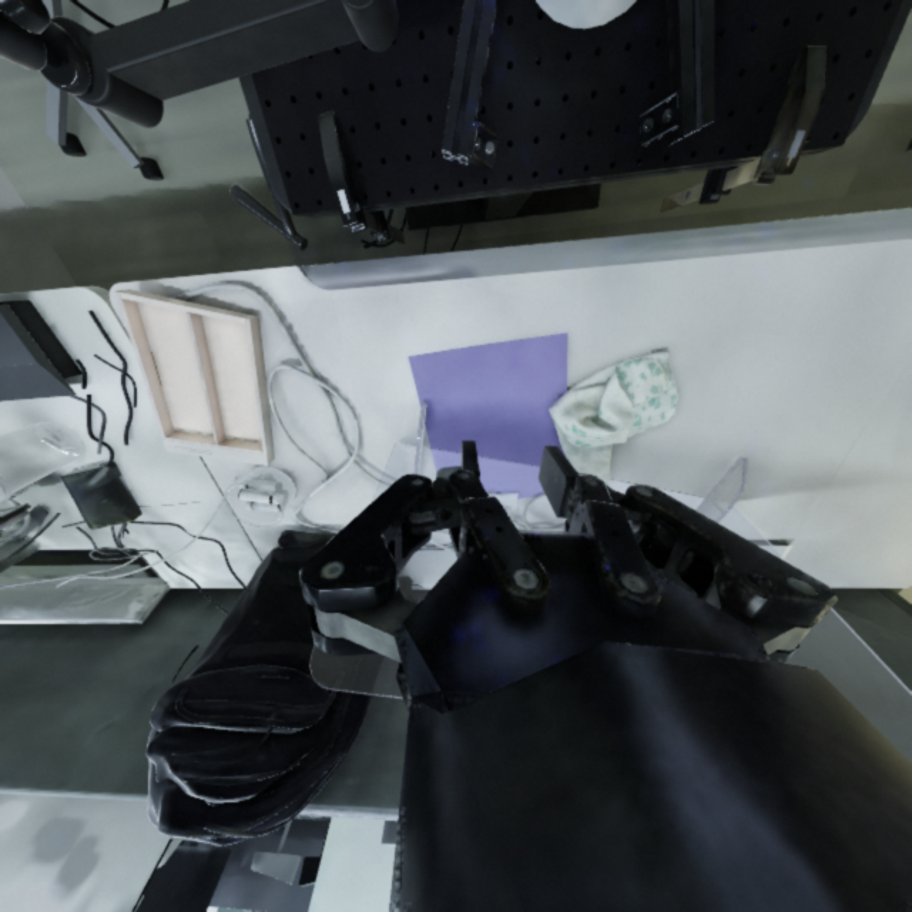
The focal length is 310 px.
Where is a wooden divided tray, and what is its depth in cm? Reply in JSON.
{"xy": [190, 351], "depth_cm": 52.0}
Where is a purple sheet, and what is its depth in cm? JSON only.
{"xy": [522, 391], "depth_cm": 53.8}
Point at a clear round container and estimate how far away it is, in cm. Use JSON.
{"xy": [280, 490], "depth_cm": 62.4}
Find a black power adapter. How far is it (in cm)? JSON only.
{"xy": [110, 505], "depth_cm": 69.6}
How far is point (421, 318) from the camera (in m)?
0.49
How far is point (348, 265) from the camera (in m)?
0.46
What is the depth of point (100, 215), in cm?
103.8
